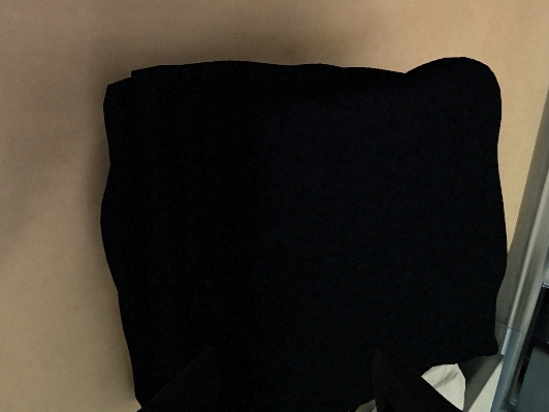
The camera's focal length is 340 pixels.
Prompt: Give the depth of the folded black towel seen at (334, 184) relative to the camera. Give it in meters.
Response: 0.110

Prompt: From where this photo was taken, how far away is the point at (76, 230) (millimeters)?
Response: 156

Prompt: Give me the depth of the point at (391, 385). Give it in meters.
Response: 0.085

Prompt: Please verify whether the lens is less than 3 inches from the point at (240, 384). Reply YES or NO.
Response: NO.

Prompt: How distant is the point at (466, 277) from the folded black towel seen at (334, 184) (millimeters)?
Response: 114

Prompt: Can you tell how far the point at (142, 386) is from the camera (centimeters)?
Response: 18.5

